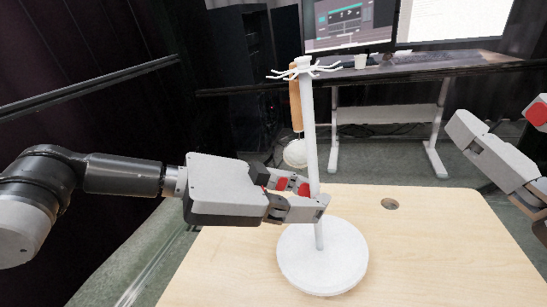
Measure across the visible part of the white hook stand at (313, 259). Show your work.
Physical span ≈ 20.3 cm
Edge pixels: (279, 269), (366, 244)
Span in the image = √((366 - 279)² + (269 - 244)²) = 91 px
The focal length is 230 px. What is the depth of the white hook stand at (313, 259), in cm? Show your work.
Distance = focal length · physical span / span in the image = 230 · 20.3 / 91 = 51.3 cm
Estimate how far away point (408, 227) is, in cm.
61.0
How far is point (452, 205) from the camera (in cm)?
65.0
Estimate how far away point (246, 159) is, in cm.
219.6
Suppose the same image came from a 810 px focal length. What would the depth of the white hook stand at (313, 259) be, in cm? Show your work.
Distance = focal length · physical span / span in the image = 810 · 20.3 / 91 = 180.7 cm
